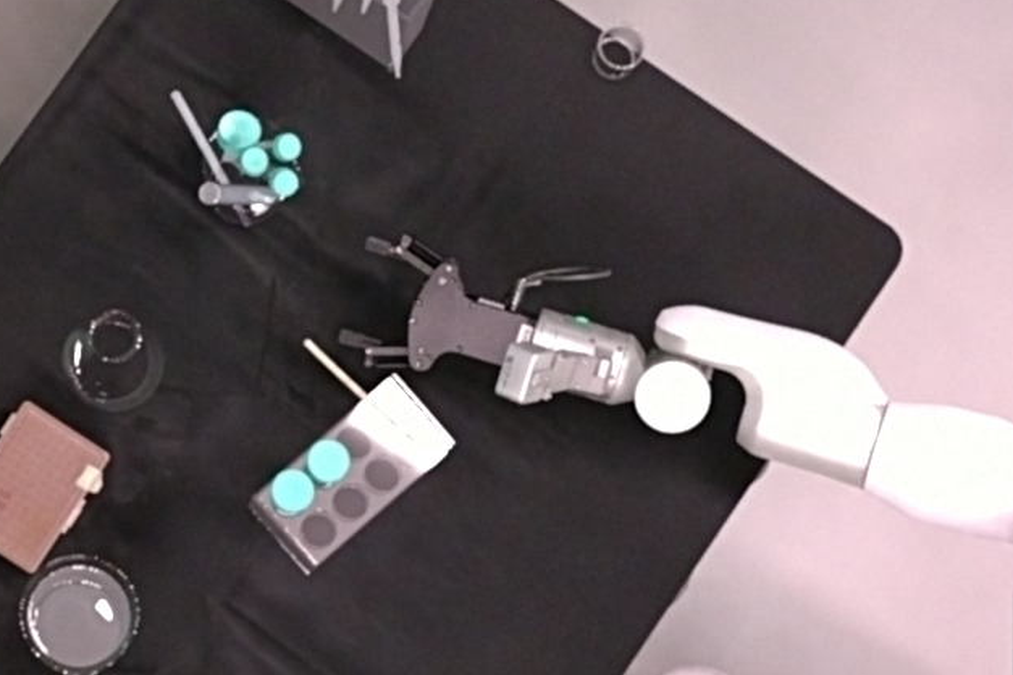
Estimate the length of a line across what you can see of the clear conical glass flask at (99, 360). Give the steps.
True size ≈ 8.3 cm
Edges: (61, 360), (164, 360)
Apparent size = 164 − 61 = 103 px
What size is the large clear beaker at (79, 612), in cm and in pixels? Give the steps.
True size ≈ 9.5 cm
Edges: (35, 657), (120, 571)
Apparent size = √((120 − 35)² + (657 − 571)²) = 121 px
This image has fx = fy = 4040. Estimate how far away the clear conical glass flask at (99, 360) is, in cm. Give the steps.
Depth = focal length × true size / apparent size = 4040 × 8.3 / 103 = 325.6 cm
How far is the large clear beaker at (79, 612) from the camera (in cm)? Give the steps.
Depth = focal length × true size / apparent size = 4040 × 9.5 / 121 = 317.2 cm
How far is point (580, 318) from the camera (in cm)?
318.7
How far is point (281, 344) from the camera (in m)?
3.306
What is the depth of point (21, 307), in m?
3.299
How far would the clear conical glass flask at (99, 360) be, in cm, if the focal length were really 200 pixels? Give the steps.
Depth = focal length × true size / apparent size = 200 × 8.3 / 103 = 16.1 cm
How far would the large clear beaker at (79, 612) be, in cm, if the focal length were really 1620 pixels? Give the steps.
Depth = focal length × true size / apparent size = 1620 × 9.5 / 121 = 127.2 cm
